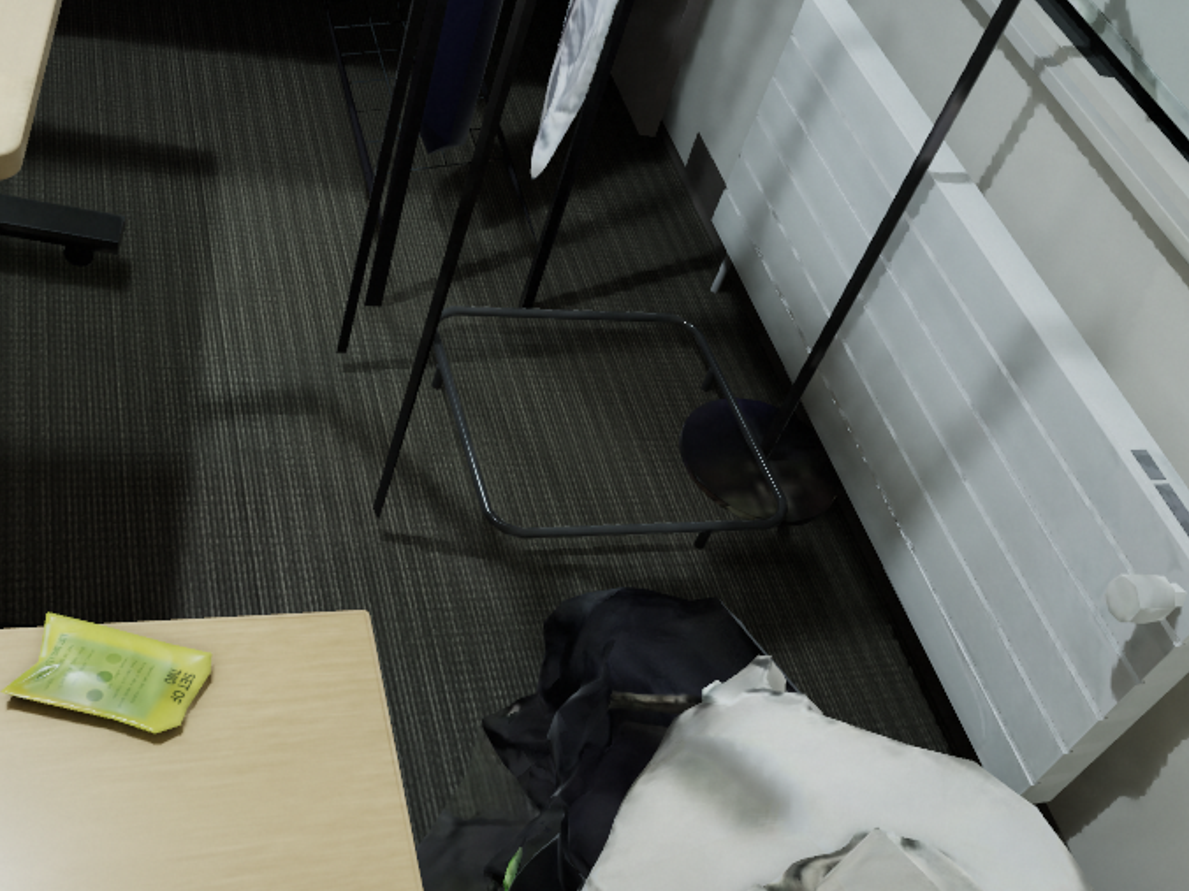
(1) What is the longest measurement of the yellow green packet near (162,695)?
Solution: 0.089 m
